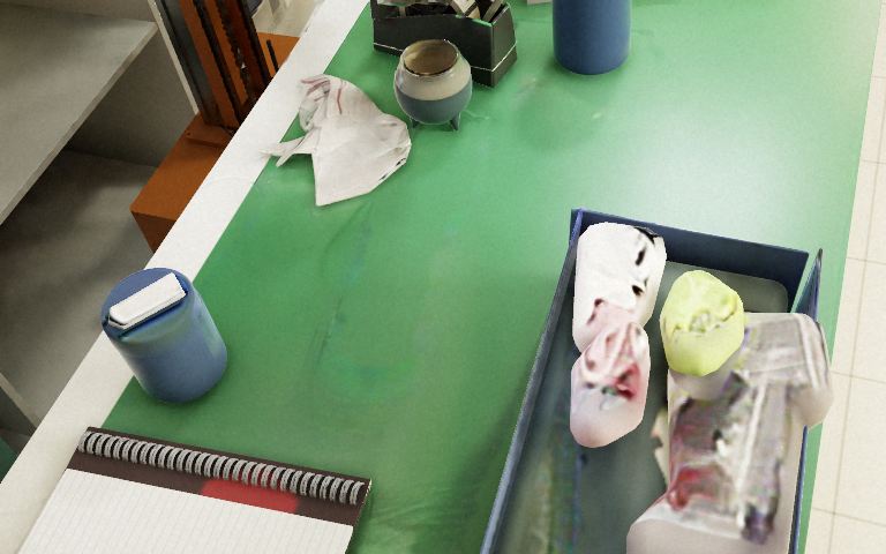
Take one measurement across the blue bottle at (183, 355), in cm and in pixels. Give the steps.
Physical size ≈ 8.1 cm
Edges: (143, 387), (216, 329)
Size in the image = √((216 − 143)² + (387 − 329)²) = 93 px
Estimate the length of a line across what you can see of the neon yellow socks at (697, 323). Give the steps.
Physical size ≈ 6.1 cm
Edges: (659, 323), (744, 323)
Size in the image = 744 − 659 = 85 px
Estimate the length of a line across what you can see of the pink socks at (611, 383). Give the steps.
Physical size ≈ 5.4 cm
Edges: (571, 382), (648, 384)
Size in the image = √((648 − 571)² + (384 − 382)²) = 77 px
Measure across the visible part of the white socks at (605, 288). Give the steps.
Physical size ≈ 6.5 cm
Edges: (574, 286), (657, 292)
Size in the image = √((657 − 574)² + (292 − 286)²) = 83 px
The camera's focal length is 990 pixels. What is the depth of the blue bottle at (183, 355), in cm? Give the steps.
Depth = focal length × physical size / size in the image = 990 × 8.1 / 93 = 86.2 cm
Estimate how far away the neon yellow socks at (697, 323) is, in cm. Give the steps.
Depth = focal length × physical size / size in the image = 990 × 6.1 / 85 = 71.0 cm
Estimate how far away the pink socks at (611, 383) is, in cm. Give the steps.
Depth = focal length × physical size / size in the image = 990 × 5.4 / 77 = 69.4 cm
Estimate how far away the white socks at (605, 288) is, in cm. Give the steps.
Depth = focal length × physical size / size in the image = 990 × 6.5 / 83 = 77.5 cm
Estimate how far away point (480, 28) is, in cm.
103.5
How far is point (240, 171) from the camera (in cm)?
105.1
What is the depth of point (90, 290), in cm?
224.9
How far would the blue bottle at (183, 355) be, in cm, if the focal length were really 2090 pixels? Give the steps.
Depth = focal length × physical size / size in the image = 2090 × 8.1 / 93 = 182.0 cm
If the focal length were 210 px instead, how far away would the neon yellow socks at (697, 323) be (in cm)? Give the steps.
Depth = focal length × physical size / size in the image = 210 × 6.1 / 85 = 15.1 cm
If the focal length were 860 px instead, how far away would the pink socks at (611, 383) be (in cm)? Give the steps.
Depth = focal length × physical size / size in the image = 860 × 5.4 / 77 = 60.3 cm
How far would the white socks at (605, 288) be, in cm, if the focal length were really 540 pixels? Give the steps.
Depth = focal length × physical size / size in the image = 540 × 6.5 / 83 = 42.3 cm
